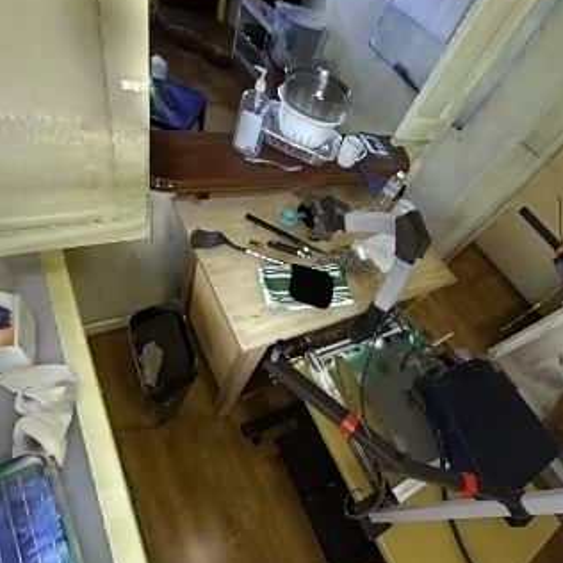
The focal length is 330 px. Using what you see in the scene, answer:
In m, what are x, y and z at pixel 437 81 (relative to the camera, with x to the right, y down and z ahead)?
(0.649, -0.799, 1.490)

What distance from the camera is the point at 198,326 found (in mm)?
1685

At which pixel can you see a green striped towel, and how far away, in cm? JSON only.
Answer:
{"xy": [280, 278], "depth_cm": 113.7}

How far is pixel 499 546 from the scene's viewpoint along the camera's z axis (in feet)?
2.886

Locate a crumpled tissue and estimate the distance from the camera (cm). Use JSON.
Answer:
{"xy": [38, 435], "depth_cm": 65.2}

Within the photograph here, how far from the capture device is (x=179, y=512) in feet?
4.506

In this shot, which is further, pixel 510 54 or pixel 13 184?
pixel 510 54

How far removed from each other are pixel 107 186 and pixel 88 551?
26.97 inches

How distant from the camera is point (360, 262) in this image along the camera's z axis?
4.338 ft

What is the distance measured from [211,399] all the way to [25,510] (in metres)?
1.170

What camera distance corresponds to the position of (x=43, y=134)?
1.547ft

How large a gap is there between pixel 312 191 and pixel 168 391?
1026mm

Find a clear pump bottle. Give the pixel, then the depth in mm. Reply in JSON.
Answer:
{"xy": [255, 98], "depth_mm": 1134}

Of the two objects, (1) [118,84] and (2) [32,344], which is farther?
(2) [32,344]

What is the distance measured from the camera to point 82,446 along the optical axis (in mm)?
701

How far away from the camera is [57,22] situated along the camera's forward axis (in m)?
0.398

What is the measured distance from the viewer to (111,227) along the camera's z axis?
2.069 feet

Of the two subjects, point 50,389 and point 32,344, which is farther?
point 32,344

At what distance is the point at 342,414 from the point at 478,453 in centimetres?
69.4

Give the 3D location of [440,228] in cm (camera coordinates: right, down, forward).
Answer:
(132.0, -37.8, 281.8)

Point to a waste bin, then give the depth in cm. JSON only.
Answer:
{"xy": [163, 394], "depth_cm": 118.1}
